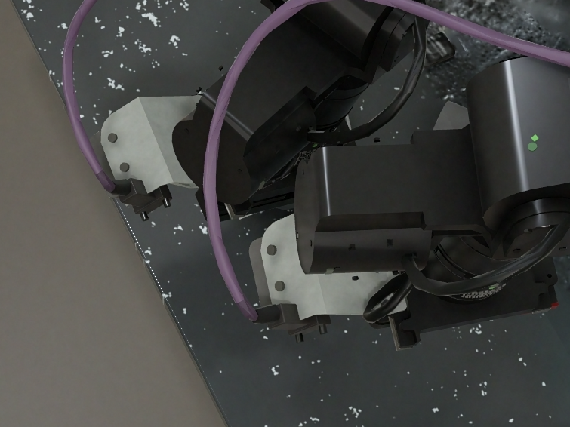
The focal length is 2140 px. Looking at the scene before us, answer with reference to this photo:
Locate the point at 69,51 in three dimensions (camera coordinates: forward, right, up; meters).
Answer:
(1.209, -0.121, 0.091)

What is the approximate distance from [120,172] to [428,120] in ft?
0.856

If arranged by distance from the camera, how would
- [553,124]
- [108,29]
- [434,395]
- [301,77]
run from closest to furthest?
[553,124]
[301,77]
[434,395]
[108,29]

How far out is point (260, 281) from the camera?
1.146 meters

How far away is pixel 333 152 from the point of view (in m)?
1.021

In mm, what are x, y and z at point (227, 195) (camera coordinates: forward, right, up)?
(1182, -32, 10)

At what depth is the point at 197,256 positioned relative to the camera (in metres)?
1.386

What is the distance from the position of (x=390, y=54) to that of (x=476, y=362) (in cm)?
28.5

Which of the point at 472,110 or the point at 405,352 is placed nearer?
the point at 472,110

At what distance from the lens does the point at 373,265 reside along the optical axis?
3.427 ft

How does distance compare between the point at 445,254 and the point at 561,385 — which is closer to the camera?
the point at 445,254

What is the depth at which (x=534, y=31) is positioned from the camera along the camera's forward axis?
1458 mm

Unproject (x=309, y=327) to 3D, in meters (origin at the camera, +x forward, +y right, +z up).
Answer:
(1.129, 0.013, -0.060)

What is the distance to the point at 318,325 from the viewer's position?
1.129 metres

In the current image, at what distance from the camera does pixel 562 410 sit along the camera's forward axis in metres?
1.352

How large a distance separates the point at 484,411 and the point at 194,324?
0.192 m

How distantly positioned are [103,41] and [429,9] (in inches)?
18.80

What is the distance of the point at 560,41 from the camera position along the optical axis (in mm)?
1456

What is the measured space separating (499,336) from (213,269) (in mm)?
188

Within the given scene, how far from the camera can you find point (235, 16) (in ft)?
4.776

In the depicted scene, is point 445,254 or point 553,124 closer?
point 553,124

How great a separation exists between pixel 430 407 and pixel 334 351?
7.1 cm

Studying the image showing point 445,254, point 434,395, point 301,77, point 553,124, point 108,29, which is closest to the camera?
point 553,124
